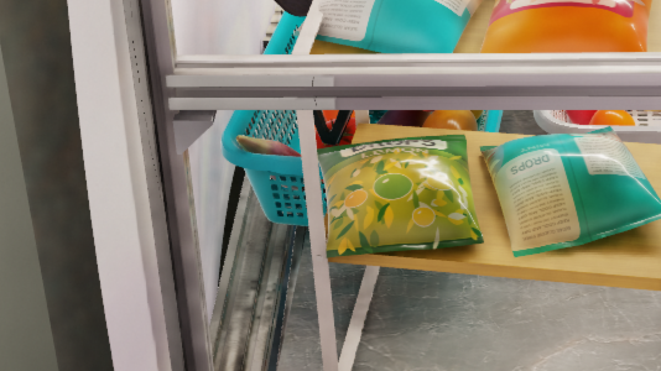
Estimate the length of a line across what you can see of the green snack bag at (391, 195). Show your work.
Physical span ≈ 12.1 cm
Endpoints: (327, 201), (471, 188)
Apparent span = sqrt((471 - 327)^2 + (201 - 188)^2) = 145 px
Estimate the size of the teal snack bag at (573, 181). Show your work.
Physical span ≈ 12.0 cm
Endpoints: (500, 205), (637, 162)
Apparent span = sqrt((637 - 500)^2 + (205 - 162)^2) = 144 px
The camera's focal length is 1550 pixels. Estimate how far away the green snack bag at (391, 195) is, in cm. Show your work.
Depth = focal length * physical span / apparent span = 1550 * 12.1 / 145 = 129.3 cm
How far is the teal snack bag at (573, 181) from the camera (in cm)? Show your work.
Depth = focal length * physical span / apparent span = 1550 * 12.0 / 144 = 129.2 cm
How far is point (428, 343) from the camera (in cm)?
141.5
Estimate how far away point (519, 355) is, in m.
1.389
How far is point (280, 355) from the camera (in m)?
1.420
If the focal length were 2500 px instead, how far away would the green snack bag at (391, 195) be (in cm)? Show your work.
Depth = focal length * physical span / apparent span = 2500 * 12.1 / 145 = 208.6 cm
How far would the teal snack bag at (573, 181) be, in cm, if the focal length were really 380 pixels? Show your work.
Depth = focal length * physical span / apparent span = 380 * 12.0 / 144 = 31.7 cm
